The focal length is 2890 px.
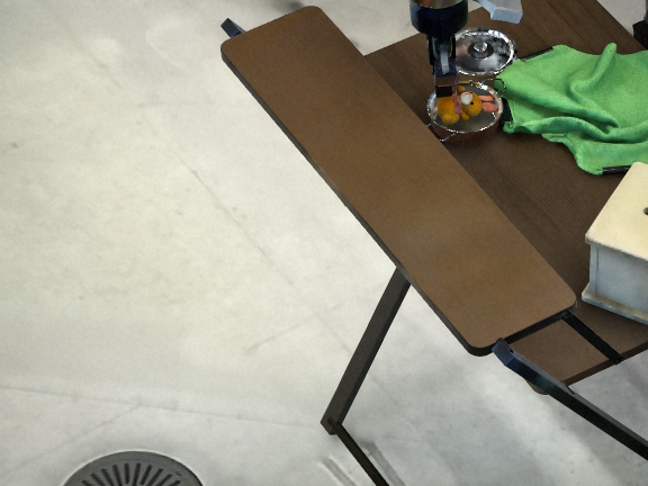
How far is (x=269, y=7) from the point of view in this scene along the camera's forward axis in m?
5.018

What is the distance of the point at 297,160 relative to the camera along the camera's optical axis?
4758 millimetres

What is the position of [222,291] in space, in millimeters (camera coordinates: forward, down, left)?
(4563, 77, 161)

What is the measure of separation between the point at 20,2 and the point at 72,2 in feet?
0.298

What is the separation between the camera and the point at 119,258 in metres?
4.621

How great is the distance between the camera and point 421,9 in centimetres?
362.4

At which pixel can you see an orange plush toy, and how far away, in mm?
(469,100), 3753 mm

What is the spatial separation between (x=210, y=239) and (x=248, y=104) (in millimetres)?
315

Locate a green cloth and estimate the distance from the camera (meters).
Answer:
(621, 98), 3.811 meters

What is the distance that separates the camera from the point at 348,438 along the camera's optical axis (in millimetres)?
4303

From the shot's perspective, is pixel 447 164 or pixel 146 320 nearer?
pixel 447 164

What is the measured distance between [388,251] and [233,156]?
1333 mm

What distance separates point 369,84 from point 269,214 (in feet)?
3.402

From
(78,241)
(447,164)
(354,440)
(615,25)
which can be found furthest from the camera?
(78,241)

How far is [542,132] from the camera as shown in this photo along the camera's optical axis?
3.757 meters

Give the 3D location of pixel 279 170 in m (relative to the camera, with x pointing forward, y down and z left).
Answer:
(4.744, -0.119, 0.073)

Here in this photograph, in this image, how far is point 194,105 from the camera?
4857 mm

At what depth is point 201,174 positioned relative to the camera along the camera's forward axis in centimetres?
474.3

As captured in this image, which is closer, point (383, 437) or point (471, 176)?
point (471, 176)
